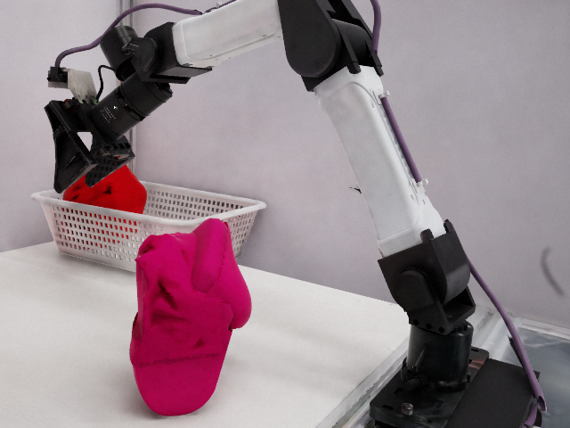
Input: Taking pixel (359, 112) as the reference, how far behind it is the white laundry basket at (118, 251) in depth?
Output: 345 mm
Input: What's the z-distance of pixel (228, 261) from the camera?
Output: 543 mm
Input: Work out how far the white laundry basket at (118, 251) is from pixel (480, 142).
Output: 595 mm
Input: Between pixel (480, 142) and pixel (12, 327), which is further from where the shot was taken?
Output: pixel (480, 142)
